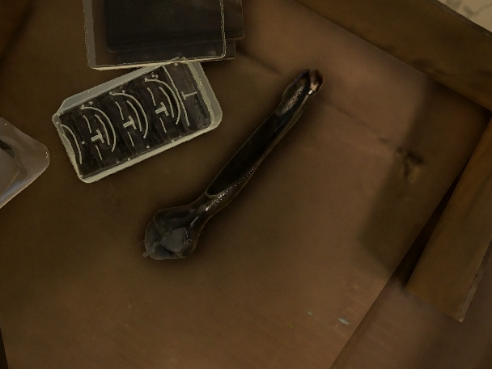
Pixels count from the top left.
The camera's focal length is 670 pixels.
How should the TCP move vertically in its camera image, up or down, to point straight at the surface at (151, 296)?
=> Down
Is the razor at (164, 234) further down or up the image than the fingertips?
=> Up
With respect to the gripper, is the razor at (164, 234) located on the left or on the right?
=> Left
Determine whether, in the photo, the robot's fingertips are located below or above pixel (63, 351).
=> Above
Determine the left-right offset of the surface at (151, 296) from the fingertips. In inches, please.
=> 1.9 inches to the left
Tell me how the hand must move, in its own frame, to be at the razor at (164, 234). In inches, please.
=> 1.5 inches to the left, 4.1 inches down, 7.8 inches forward
